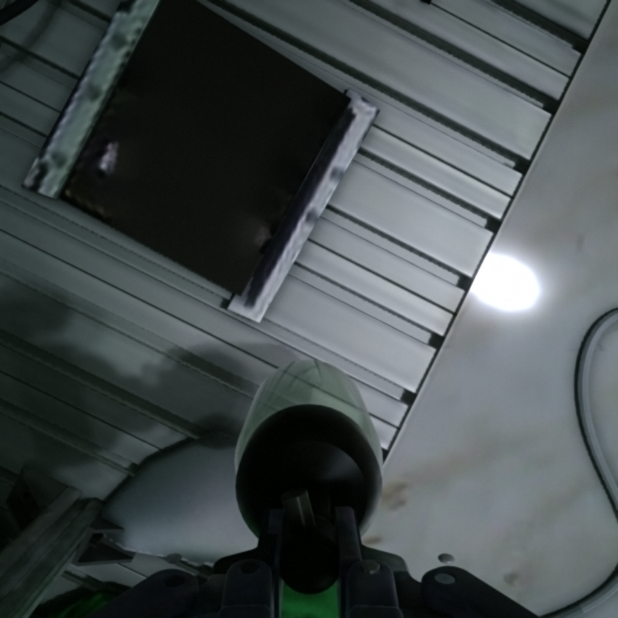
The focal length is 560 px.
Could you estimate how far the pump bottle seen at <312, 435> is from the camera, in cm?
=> Maybe 21.1 cm.
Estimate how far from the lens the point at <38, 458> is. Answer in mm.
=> 396 mm, roughly.
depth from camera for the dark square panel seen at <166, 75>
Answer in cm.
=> Somewhere near 36.5 cm.
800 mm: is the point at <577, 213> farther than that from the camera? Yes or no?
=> No.
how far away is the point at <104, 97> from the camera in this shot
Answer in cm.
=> 36.7 cm from the camera.
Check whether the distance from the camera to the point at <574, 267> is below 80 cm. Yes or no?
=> Yes.
